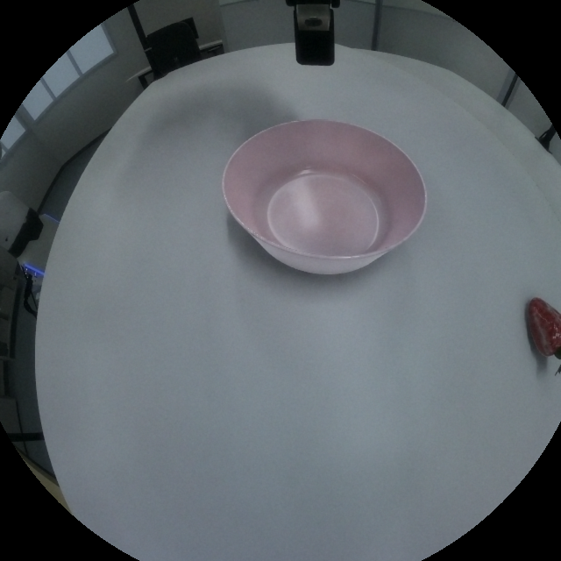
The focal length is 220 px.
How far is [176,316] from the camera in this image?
0.435ft

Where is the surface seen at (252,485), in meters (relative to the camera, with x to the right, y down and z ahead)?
(-0.017, 0.124, 0.088)

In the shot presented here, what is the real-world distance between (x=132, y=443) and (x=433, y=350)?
0.716 ft

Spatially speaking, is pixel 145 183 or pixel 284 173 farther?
pixel 145 183

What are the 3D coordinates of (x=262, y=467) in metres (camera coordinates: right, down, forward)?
(-0.011, 0.110, 0.093)

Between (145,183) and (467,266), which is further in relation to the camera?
(145,183)

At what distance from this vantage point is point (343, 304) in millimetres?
125

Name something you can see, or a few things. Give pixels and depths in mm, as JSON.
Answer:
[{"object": "pink bowl", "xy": [295, 187], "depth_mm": 158}]

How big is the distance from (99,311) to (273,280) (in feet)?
0.51

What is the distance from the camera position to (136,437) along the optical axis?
102mm

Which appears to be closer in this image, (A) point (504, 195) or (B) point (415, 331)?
(B) point (415, 331)

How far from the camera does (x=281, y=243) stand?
5.50 inches

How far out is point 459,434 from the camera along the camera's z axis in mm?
82

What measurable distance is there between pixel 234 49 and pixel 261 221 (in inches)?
60.67

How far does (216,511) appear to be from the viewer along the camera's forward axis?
0.261 feet

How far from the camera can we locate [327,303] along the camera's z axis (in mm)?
126

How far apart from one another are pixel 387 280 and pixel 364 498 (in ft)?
0.47

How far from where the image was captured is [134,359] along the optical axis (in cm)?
12.4
